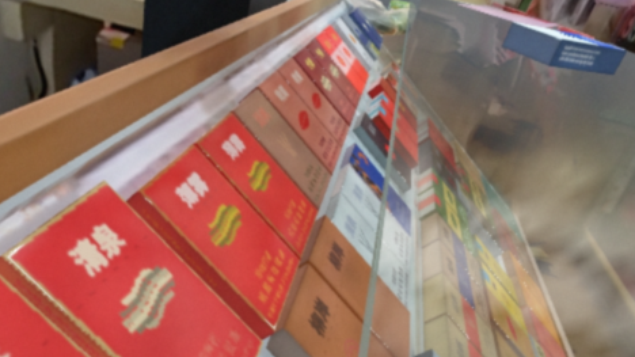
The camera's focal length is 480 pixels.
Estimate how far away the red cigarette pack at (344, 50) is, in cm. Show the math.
Real span ≈ 8.2 cm
Opposite edges: (326, 27), (367, 79)
Span in the image = √((367 − 326)² + (79 − 27)²) = 66 px
Depth = focal length × real span / span in the image = 480 × 8.2 / 66 = 59.6 cm
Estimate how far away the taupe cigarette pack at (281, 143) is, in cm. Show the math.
Real span ≈ 8.1 cm
Opposite edges: (243, 100), (325, 192)
Span in the image = √((325 − 243)² + (192 − 100)²) = 123 px
Depth = focal length × real span / span in the image = 480 × 8.1 / 123 = 31.6 cm
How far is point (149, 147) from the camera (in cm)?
24.0
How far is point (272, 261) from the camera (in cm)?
22.9
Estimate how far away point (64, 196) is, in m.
0.18
